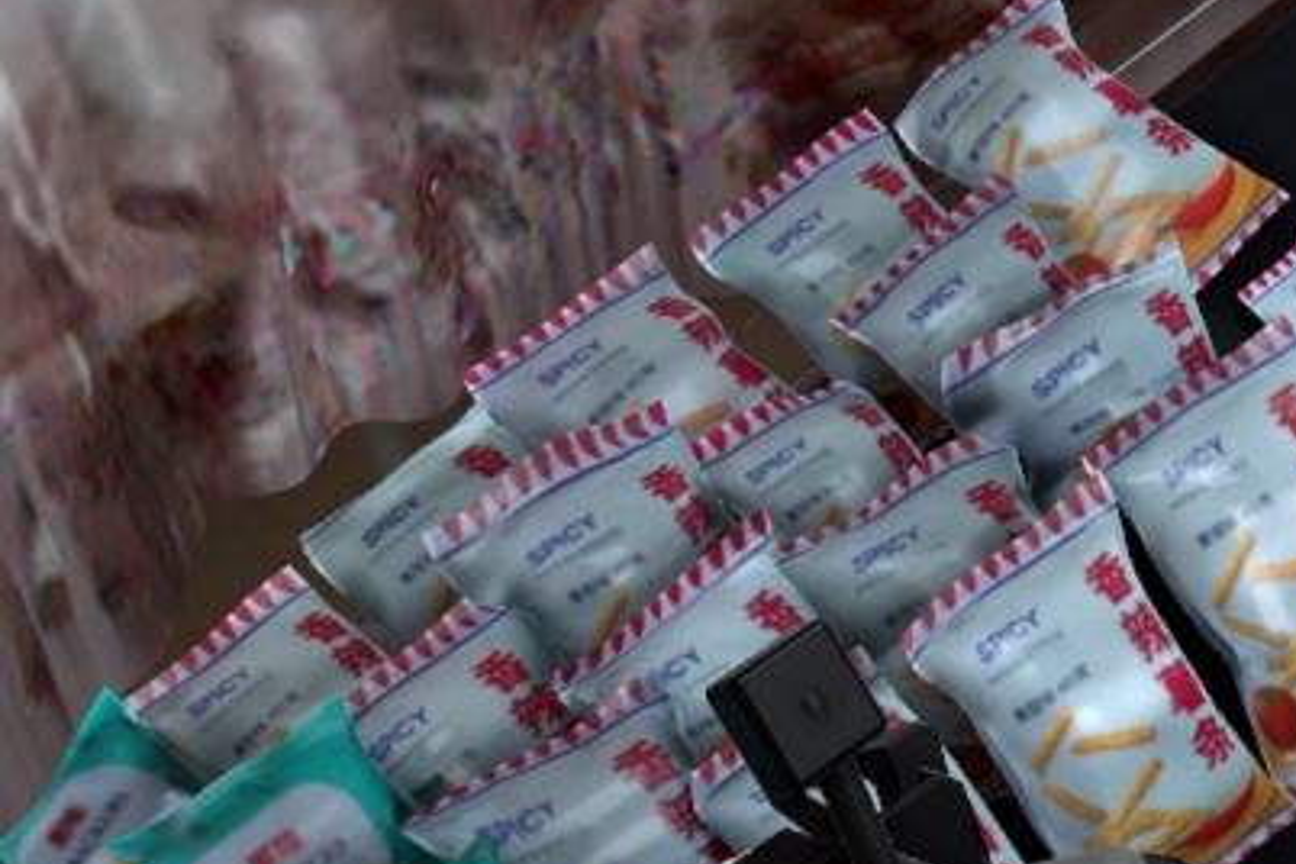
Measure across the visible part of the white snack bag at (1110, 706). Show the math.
True size ≈ 7.8 cm
Edge pixels: (1009, 780), (1182, 655)
Size in pixels = √((1182 − 1009)² + (780 − 655)²) = 213 px
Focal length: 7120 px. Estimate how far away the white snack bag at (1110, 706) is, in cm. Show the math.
Distance from the camera = focal length × true size ÷ size in pixels = 7120 × 7.8 ÷ 213 = 260.7 cm
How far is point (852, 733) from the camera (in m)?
2.219
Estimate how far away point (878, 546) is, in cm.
261.1
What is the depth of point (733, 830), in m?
2.529
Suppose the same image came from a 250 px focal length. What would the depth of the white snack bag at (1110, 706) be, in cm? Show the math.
Distance from the camera = focal length × true size ÷ size in pixels = 250 × 7.8 ÷ 213 = 9.2 cm
